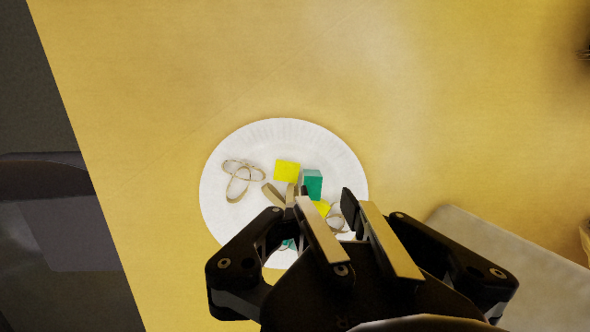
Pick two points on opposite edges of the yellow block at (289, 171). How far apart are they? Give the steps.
Actual size ≈ 3.2 cm
Edges: (274, 169), (298, 173)
Size in the image = √((298 − 274)² + (173 − 169)²) = 24 px
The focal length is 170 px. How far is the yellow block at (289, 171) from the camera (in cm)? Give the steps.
Depth = focal length × actual size ÷ size in the image = 170 × 3.2 ÷ 24 = 22.7 cm
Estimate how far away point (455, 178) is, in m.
0.25
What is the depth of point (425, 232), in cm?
10.2
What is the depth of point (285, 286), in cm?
6.8
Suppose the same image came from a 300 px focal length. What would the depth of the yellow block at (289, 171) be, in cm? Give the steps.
Depth = focal length × actual size ÷ size in the image = 300 × 3.2 ÷ 24 = 40.0 cm
